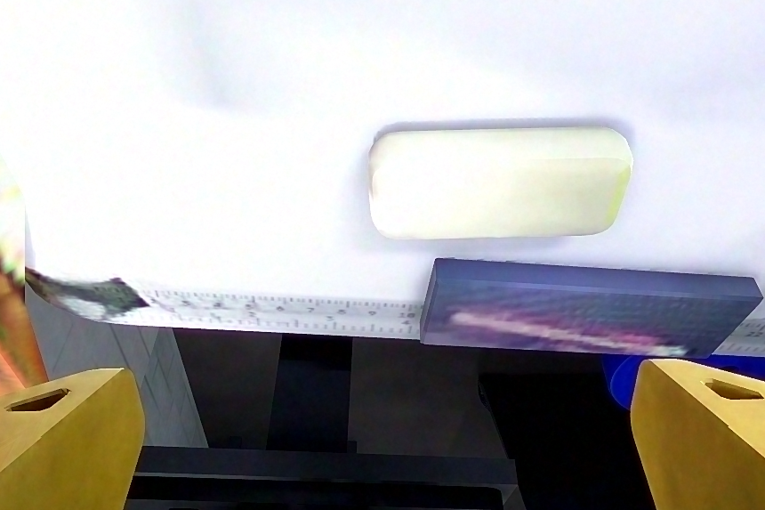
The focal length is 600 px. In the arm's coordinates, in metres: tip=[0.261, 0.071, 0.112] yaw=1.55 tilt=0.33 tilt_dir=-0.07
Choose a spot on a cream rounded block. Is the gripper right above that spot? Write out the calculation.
Cream rounded block: at (495, 176)
Where the gripper would land: (387, 113)
Error right in the picture ≈ 0.023 m
Error up in the picture ≈ -0.007 m
Picture right, in the arm's axes = (cos(yaw), sin(yaw)) = (cos(1.55), sin(1.55)) = (0.021, 1.000)
Picture up, in the arm's axes = (-sin(yaw), cos(yaw)) = (-1.000, 0.021)
Move = error right · picture right + error up · picture up = 0.023 · (0.021, 1.000) + (-0.007) · (-1.000, 0.021) = (0.007, 0.023) m
New position = tip + move = (0.261, 0.071) + (0.007, 0.023) = (0.268, 0.094) m
Length of the move = √(0.007² + 0.023²) = 0.024 m
Lined up (within 0.02 m)? 0.024 ≥ 0.02, so no
